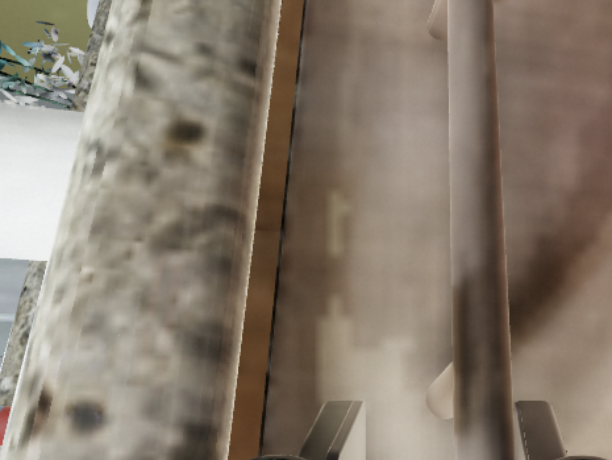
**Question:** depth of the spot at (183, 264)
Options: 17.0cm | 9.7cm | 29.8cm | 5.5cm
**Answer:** 17.0cm

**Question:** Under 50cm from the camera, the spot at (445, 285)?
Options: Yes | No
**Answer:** Yes

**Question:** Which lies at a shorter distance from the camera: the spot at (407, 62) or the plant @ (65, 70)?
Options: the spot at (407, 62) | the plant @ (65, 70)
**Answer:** the spot at (407, 62)

